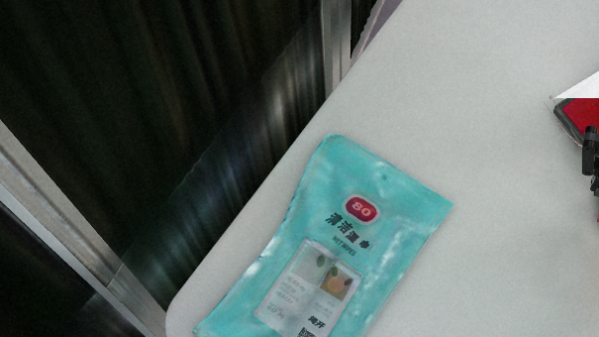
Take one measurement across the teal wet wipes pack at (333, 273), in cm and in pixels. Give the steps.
Real size ≈ 14.4 cm
Edge pixels: (273, 236), (384, 305)
Apparent size = √((384 - 273)² + (305 - 236)²) = 131 px
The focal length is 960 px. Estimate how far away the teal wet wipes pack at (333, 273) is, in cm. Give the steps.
Distance from the camera = focal length · real size / apparent size = 960 · 14.4 / 131 = 105.5 cm
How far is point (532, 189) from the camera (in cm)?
109.8
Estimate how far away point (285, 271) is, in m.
1.04
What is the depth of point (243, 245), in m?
1.07
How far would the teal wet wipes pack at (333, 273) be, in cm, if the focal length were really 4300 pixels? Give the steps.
Distance from the camera = focal length · real size / apparent size = 4300 · 14.4 / 131 = 472.7 cm
